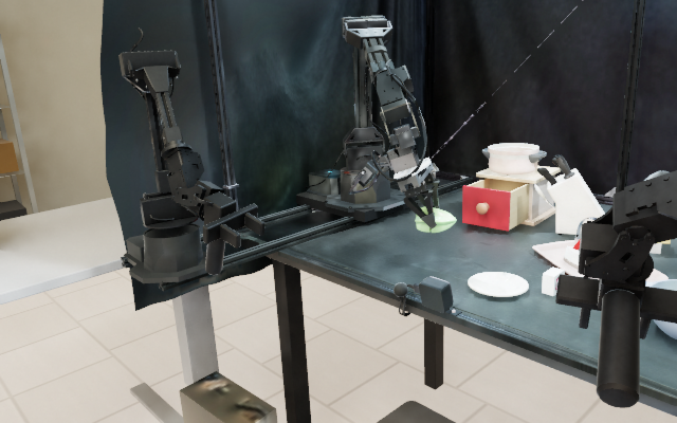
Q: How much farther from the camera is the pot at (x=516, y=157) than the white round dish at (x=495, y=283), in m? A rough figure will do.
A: 0.3 m
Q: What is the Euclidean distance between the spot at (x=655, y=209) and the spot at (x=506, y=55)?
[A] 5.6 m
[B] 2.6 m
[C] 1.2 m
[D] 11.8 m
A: [C]
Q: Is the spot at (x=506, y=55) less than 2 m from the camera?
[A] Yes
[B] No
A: [A]
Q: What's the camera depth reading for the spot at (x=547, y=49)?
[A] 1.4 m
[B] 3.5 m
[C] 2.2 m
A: [A]
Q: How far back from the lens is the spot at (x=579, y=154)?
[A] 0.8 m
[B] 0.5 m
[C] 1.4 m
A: [C]
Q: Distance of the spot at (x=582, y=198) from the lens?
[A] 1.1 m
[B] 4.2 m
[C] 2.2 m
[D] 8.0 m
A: [A]
